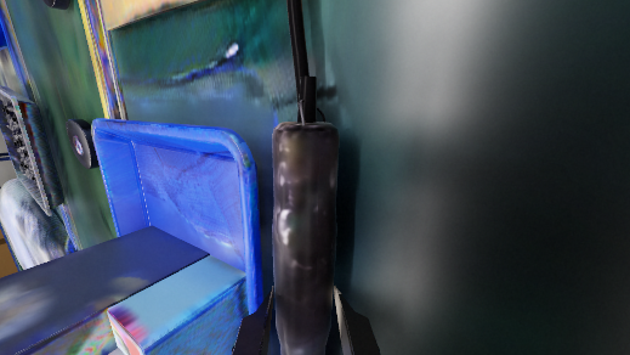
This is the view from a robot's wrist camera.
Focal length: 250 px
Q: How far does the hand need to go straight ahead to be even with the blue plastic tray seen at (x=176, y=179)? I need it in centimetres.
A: 11.2
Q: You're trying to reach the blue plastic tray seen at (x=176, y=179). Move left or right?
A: left
